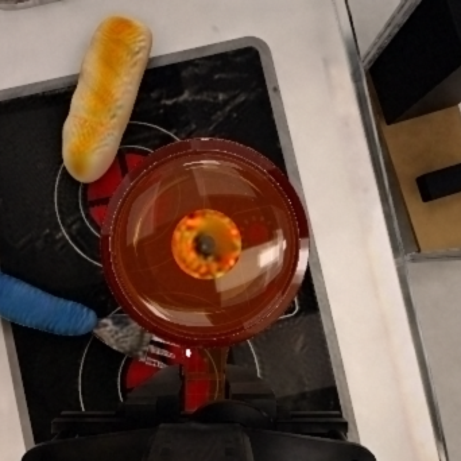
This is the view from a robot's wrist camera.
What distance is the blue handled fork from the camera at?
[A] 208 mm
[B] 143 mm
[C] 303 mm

A

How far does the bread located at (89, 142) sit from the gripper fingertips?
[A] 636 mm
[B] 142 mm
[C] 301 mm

B

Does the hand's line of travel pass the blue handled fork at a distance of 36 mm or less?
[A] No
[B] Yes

A

